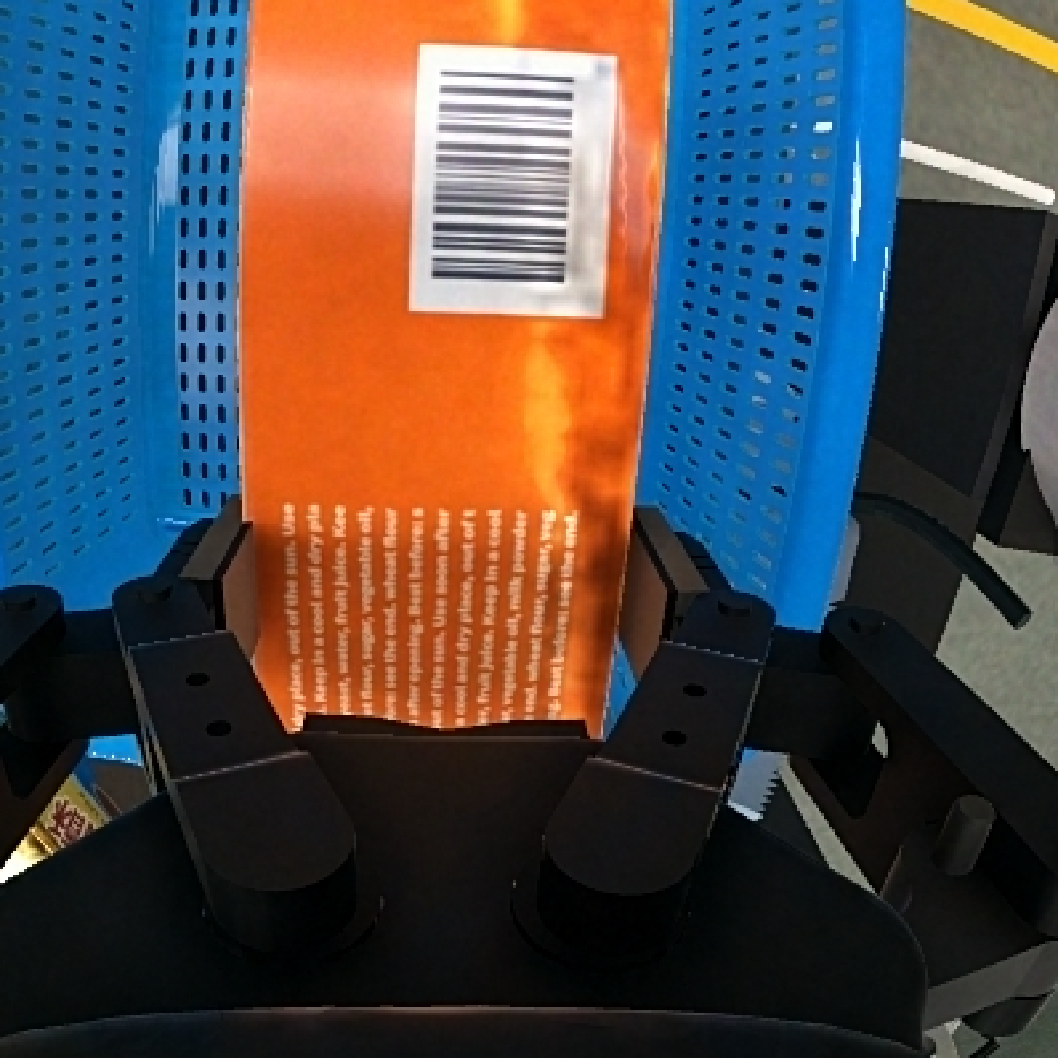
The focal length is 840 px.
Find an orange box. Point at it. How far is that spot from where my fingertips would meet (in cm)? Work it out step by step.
Where the fingertips would meet: pixel (443, 551), depth: about 15.4 cm
Orange box: pixel (509, 344), depth: about 12.9 cm
Ahead = object depth - fingertip depth = 12.9 - 15.4 = -2.5 cm
Right of the fingertips: about 1.0 cm
Down from the fingertips: about -3.6 cm
Total distance = sqrt(ahead^2 + right^2 + down^2) = sqrt((-2.5)^2 + 1.0^2 + (-3.6)^2) = 4.5 cm
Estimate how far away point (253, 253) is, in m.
0.12
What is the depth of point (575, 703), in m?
0.15
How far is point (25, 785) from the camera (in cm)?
9.4
